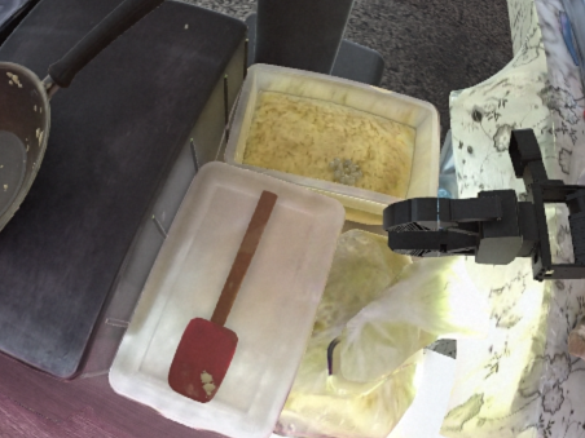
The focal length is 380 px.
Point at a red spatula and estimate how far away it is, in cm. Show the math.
Position in the image: (203, 340)
Endpoints: (186, 396), (273, 192)
Size in pixels = sqrt((273 - 186)^2 + (396 - 192)^2) = 222 px
Real size: about 25.9 cm
Distance from the camera = focal length * real size / size in pixels = 380 * 25.9 / 222 = 44.3 cm
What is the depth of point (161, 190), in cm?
37.7
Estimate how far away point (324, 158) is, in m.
0.559
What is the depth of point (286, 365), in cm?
41.0
